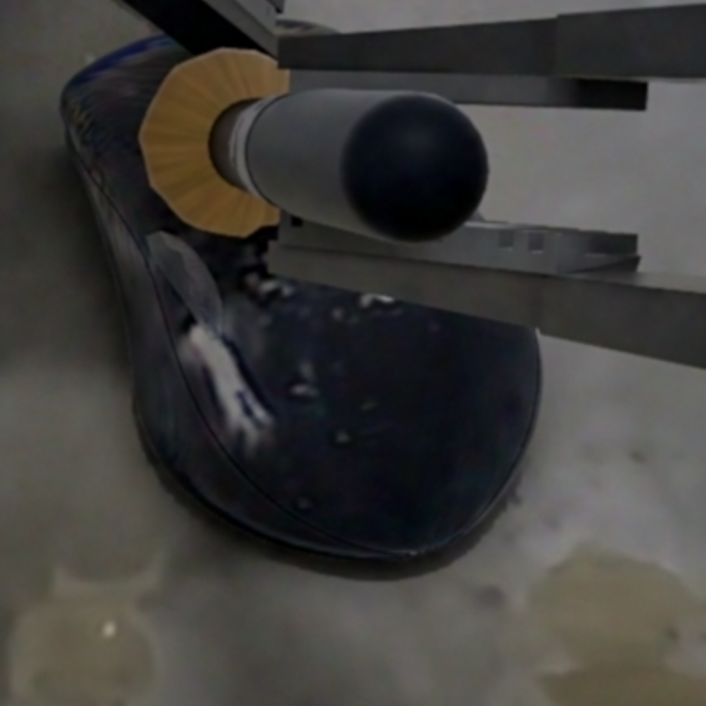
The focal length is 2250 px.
Relative to the camera, the black handled brush @ (351, 176) sits at a depth of 8 inches.
The camera sees the spot at pixel (293, 255) at a depth of 10 inches.
The camera sees the spot at pixel (75, 353) at a depth of 14 inches.
The segment joining the black handled brush @ (351, 176) and the spot at pixel (75, 353) has a length of 7 inches.
